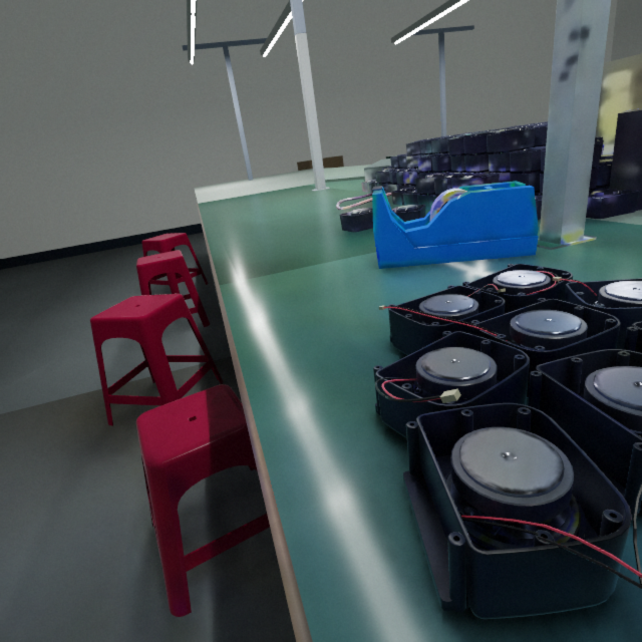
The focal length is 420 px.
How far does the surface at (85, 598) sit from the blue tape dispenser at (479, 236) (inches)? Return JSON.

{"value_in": 47.0}

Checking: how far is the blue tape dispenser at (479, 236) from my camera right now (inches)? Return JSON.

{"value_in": 21.4}

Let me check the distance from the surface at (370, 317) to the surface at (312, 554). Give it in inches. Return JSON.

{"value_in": 10.5}

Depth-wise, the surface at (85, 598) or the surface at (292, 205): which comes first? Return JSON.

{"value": "surface at (85, 598)"}

